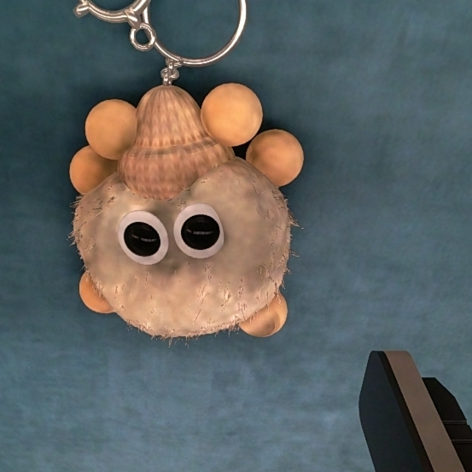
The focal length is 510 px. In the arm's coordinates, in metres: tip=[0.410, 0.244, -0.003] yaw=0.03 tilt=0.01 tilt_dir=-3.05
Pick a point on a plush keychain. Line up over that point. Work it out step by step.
Plush keychain: pixel (165, 270)
Spot straight below the gripper: (180, 266)
Gap right in the picture ≈ -0.004 m
Gap up in the picture ≈ -0.001 m
Picture right, in the arm's axes = (cos(yaw), sin(yaw)) = (cos(0.03), sin(0.03)) = (1.000, 0.030)
Picture up, in the arm's axes = (-sin(yaw), cos(yaw)) = (-0.030, 1.000)
Move = gap right × picture right + gap up × picture up = -0.004 × (1.000, 0.030) + (-0.001) × (-0.030, 1.000) = (-0.004, -0.001) m
Target = tip + move = (0.410, 0.244) + (-0.004, -0.001) = (0.406, 0.243) m
Length of the move = √((-0.004)² + (-0.001)²) = 0.004 m
Already lined up (within 0.02 m)? 0.004 < 0.02, so yes
